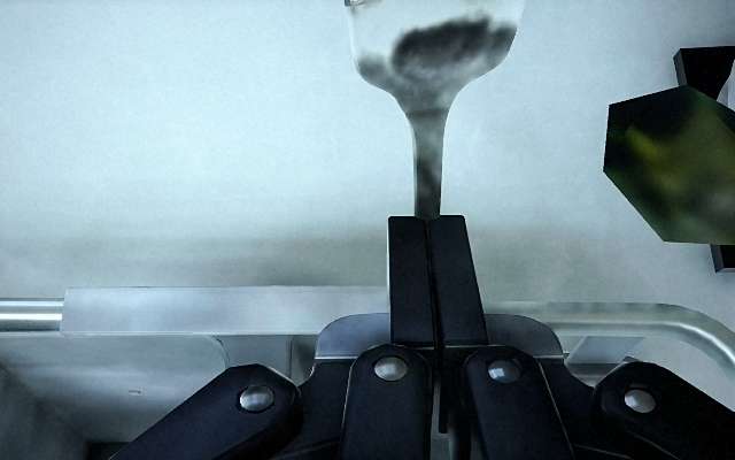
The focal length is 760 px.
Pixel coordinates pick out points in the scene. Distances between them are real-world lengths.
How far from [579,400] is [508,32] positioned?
58 mm

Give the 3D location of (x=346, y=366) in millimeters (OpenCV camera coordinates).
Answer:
(-3, 21, 116)

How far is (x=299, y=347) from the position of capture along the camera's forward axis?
0.201 m

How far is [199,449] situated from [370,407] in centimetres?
2.3

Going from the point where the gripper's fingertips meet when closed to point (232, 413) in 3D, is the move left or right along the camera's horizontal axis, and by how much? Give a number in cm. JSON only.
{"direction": "left", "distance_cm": 2.9}

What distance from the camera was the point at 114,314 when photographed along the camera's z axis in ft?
0.641

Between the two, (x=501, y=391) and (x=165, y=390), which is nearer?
(x=501, y=391)

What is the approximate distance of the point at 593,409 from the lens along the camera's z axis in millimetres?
105

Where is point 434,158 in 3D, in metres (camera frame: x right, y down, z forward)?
(0.012, -0.013, 0.136)

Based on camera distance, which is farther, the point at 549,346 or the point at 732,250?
the point at 732,250

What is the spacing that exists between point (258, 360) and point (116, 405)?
7.3 cm

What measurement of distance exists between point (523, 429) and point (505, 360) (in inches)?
0.52

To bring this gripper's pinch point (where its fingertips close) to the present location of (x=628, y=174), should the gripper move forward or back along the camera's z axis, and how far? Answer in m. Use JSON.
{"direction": "forward", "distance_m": 0.030}

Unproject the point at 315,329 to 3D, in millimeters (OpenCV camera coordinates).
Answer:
(-13, 25, 194)

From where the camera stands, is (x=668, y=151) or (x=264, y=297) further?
(x=264, y=297)

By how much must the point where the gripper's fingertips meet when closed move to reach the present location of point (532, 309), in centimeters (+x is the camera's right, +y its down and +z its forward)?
(3.1, 1.5, 4.4)

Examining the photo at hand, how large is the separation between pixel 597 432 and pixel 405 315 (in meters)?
0.034

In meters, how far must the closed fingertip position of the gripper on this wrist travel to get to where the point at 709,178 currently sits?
0.072

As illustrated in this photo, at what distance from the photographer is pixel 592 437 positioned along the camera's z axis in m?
0.105

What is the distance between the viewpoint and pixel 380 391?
0.343 feet

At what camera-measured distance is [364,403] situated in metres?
0.103

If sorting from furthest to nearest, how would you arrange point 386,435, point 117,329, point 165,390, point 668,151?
1. point 165,390
2. point 117,329
3. point 668,151
4. point 386,435

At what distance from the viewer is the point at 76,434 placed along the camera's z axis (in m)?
0.261

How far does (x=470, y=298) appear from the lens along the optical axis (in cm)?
12.5

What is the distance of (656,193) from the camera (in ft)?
0.596

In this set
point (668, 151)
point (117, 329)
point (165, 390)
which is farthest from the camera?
point (165, 390)

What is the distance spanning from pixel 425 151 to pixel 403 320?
0.032 m
